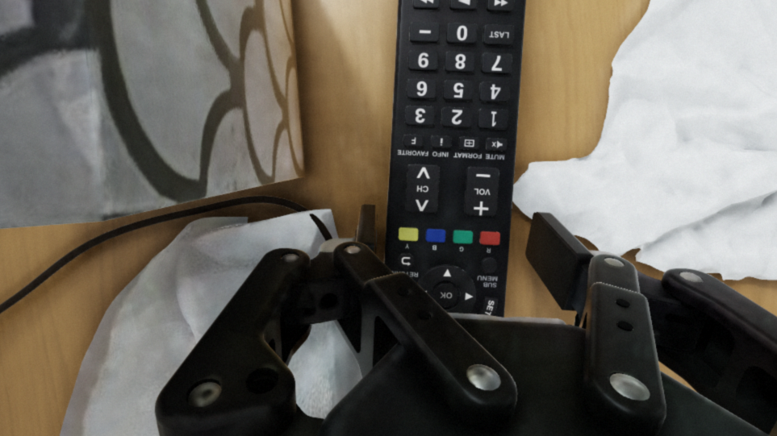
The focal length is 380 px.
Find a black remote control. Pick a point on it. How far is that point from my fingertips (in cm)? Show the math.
Where the fingertips would meet: at (450, 223), depth ≈ 16.9 cm
Black remote control: at (479, 16), depth ≈ 14.6 cm
Forward = object depth - fingertip depth = 14.6 - 16.9 = -2.3 cm
Right of the fingertips ≈ 0.6 cm
Down from the fingertips ≈ -8.1 cm
Straight-line distance = √(forward² + right² + down²) = √((-2.3)² + 0.6² + (-8.1)²) = 8.4 cm
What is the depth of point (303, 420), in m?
0.073
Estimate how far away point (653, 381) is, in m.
0.068
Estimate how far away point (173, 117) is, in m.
0.064
